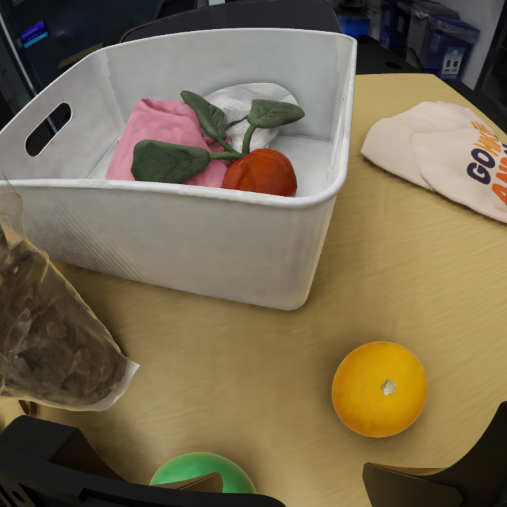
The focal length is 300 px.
how much left or right till im lined up with the orange fruit
Report lengths in inches. Right 2.3 inches.
What movement along the gripper's own three axes takes its tips to the red plush radish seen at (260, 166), in inches? Left 0.8 inches, then up 6.7 inches, then forward 6.9 inches.
In which lateral direction, left or right, does the pale pink shirt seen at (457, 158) sit relative to the gripper? Right.
